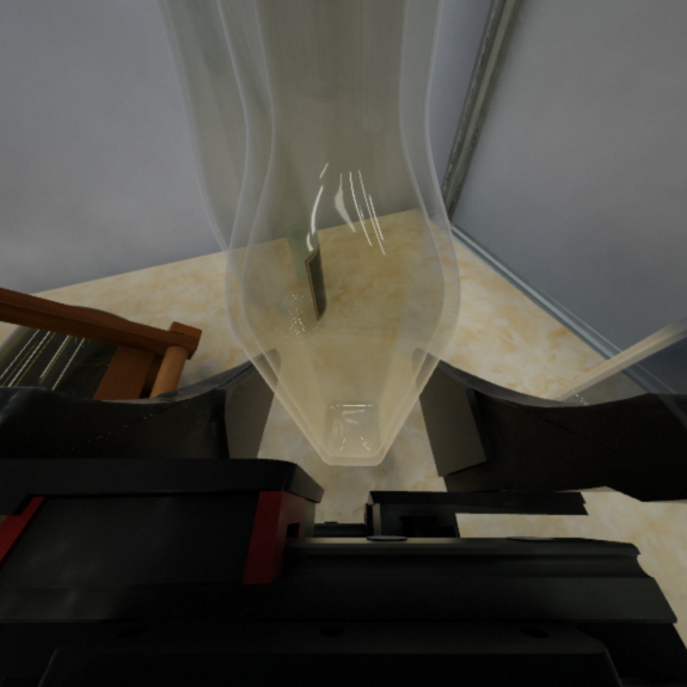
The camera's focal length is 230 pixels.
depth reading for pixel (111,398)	6 inches
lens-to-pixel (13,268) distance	13 inches
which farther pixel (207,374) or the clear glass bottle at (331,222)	Pixel (207,374)
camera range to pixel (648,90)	9 inches
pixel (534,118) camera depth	12 inches
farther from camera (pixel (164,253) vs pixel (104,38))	Pixel (164,253)
